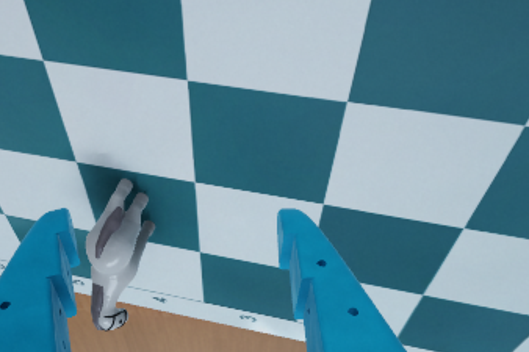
Given the gripper's current pointing direction, how far ahead of the fingertips is the grey toy horse located at (x=116, y=241) in cm?
5.8 centimetres

Given the gripper's current pointing direction, how far ahead of the fingertips is the point at (x=135, y=2) in cm?
8.3 centimetres

Given the gripper's current pointing direction, how far ahead of the fingertips is the point at (x=0, y=66) in cm?
9.8 centimetres

distance left right from fingers to the grey toy horse located at (x=116, y=241) in cm?
4.0 centimetres to the left

How far is the point at (x=135, y=2) displaced sideways from the gripper fingers in cm?
2.4 centimetres to the left

Looking at the image, how far left or right of the fingertips is the point at (x=0, y=66) in cm?
8.3 centimetres to the left

